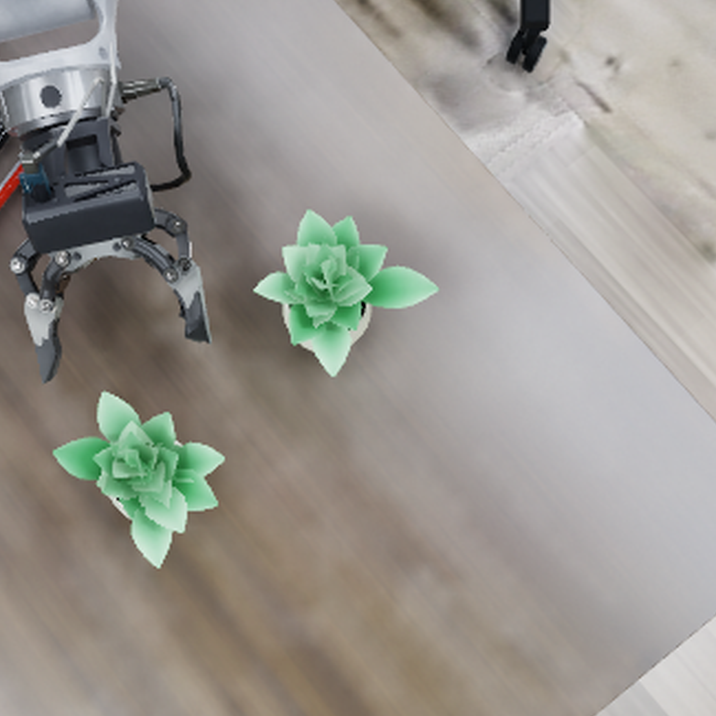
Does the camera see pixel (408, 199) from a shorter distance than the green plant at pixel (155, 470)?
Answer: No
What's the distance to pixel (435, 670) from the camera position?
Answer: About 610 millimetres
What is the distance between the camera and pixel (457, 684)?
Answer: About 608 millimetres
